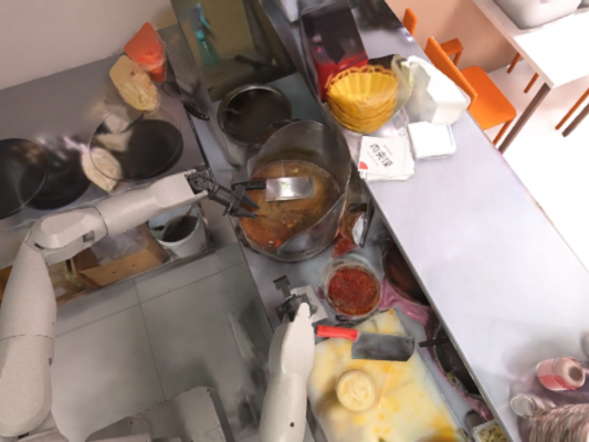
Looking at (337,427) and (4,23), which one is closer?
(337,427)

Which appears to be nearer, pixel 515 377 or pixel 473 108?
pixel 515 377

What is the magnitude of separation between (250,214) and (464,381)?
0.823 meters

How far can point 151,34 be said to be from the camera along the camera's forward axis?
71.69 inches

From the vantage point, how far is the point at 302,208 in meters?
1.429

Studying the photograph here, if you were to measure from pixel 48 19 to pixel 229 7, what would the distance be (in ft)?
2.443

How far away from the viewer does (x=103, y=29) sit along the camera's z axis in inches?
72.25

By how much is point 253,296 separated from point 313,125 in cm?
115.8

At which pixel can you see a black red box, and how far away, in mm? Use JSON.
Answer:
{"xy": [330, 51], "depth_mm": 1287}

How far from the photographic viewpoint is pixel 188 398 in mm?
1764

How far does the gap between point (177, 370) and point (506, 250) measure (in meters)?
1.624

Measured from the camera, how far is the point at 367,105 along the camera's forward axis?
1.187m

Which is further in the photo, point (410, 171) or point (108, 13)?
point (108, 13)

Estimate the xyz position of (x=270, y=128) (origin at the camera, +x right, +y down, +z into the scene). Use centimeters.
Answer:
(-7.7, -29.2, 131.8)

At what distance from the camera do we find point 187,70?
5.962 feet

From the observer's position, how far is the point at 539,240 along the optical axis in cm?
108.7

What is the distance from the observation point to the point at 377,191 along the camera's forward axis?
1.166m

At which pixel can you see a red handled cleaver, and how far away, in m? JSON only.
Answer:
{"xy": [384, 341], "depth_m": 1.288}

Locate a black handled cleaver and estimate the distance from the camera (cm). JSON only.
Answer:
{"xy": [294, 188], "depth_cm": 145.9}

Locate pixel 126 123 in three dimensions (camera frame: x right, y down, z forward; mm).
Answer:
(-682, -397, 1686)
